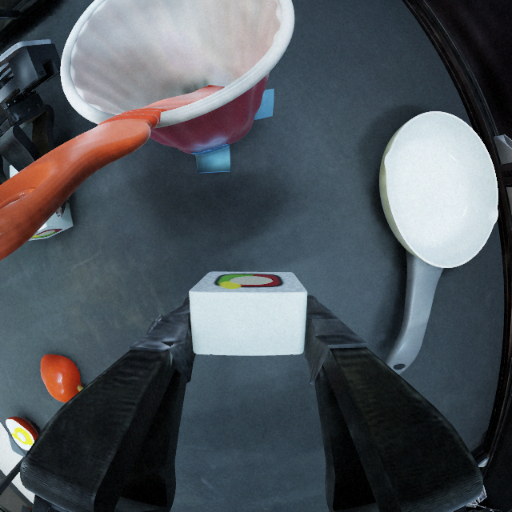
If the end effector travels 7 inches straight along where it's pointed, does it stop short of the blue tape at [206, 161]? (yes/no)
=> No
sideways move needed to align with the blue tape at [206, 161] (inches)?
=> Left by 1.3 inches
